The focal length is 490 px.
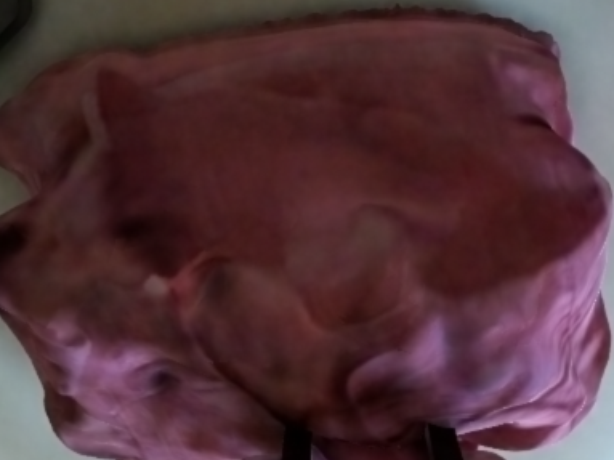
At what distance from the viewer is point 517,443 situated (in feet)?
0.42

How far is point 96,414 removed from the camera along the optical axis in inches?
5.45

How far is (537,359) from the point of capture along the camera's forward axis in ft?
0.32

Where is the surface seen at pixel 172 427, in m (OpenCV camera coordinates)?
(-0.040, 0.056, 0.130)

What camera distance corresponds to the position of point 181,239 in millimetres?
111

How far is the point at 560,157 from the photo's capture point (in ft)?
0.37

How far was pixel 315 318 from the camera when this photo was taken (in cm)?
9.1

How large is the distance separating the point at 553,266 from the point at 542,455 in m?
0.19

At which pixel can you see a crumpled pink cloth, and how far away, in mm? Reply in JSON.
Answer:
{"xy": [444, 217], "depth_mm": 109}

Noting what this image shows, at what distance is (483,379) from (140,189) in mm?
95

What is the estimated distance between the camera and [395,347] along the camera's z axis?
90mm

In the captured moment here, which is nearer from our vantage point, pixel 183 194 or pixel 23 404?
pixel 183 194

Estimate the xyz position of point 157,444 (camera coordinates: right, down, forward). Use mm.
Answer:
(-49, 68, 142)

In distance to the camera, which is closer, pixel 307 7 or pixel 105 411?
pixel 105 411

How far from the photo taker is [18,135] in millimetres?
152

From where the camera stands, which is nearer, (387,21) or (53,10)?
(387,21)

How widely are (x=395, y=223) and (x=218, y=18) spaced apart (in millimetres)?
115

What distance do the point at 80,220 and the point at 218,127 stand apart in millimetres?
47
